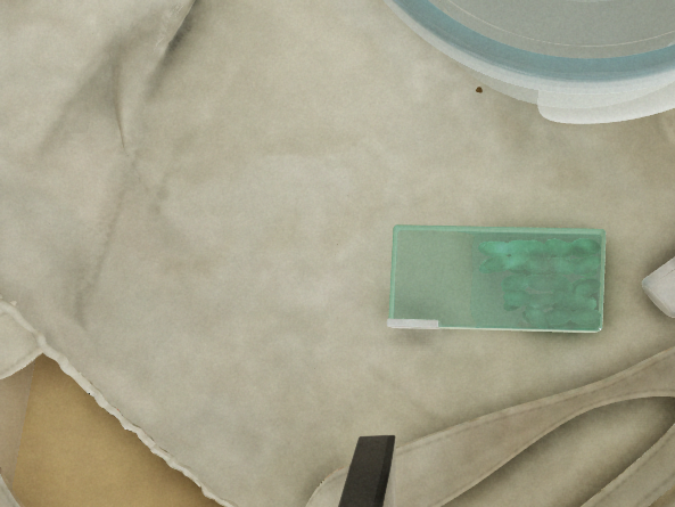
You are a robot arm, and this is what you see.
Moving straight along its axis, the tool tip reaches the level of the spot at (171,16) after 163 millimetres.
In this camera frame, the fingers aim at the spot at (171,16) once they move up.
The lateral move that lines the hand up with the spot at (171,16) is 138 millimetres left.
